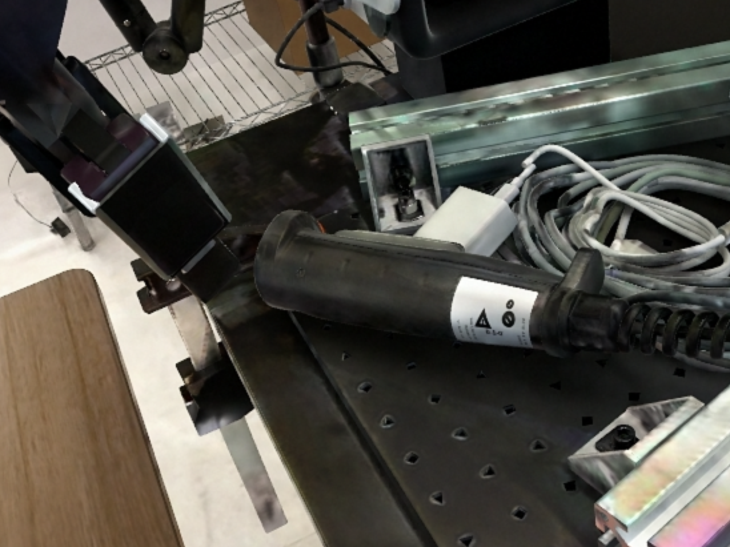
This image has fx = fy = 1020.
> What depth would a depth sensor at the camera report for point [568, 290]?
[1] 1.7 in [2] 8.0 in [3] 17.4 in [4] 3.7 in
3
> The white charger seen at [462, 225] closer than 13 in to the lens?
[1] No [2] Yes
1
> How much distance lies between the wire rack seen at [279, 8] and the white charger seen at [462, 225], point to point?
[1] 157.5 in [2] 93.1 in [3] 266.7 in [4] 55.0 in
4
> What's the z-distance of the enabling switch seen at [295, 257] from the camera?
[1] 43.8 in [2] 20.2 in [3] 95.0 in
2
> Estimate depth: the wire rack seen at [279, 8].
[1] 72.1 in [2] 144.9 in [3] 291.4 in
1
